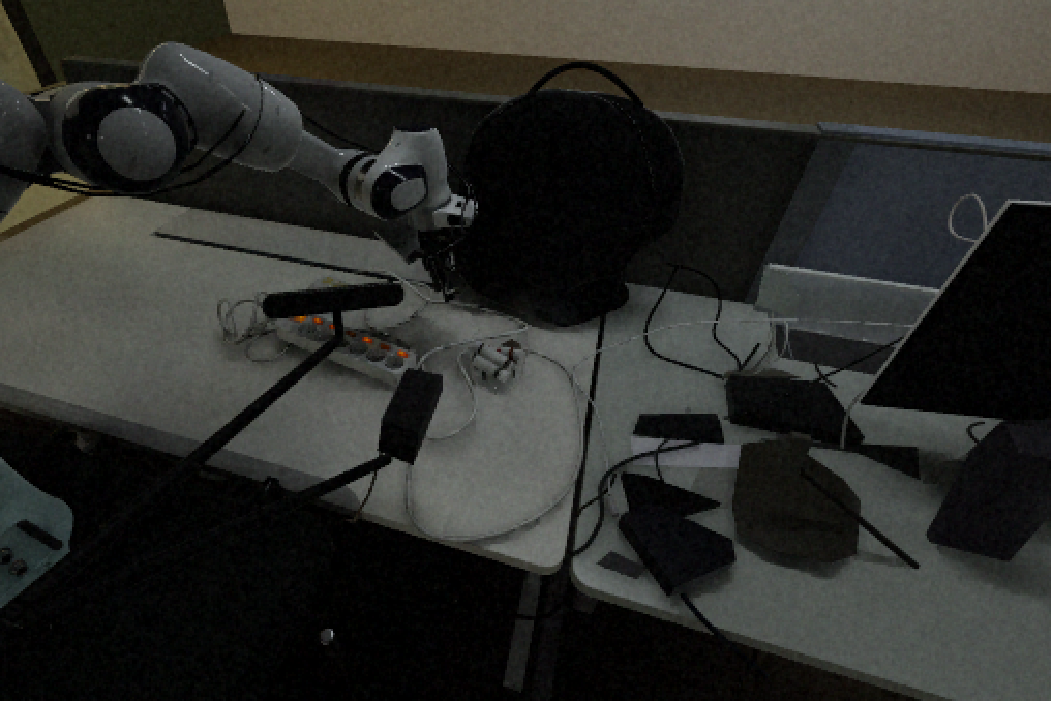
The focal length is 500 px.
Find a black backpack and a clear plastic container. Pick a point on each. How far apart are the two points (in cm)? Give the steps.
Black backpack: pixel (555, 151), depth: about 94.2 cm
Clear plastic container: pixel (497, 381), depth: about 94.3 cm
Difference across the image: about 44.4 cm
Depth difference = 94.3 - 94.2 = 0.1 cm
Straight-line distance = sqrt(difference across the image^2 + depth difference^2) = sqrt(44.4^2 + 0.1^2) = 44.4 cm
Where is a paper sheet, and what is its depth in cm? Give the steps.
Position in the image: (729, 453)
Opposite edges: (657, 453), (740, 456)
Size in pixels = sqrt((740 - 657)^2 + (456 - 453)^2) = 83 px
Real size: about 14.0 cm
Distance = focal length * real size / size in pixels = 500 * 14.0 / 83 = 84.3 cm
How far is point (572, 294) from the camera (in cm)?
110.8
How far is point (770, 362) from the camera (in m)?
1.03
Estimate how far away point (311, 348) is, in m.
1.03
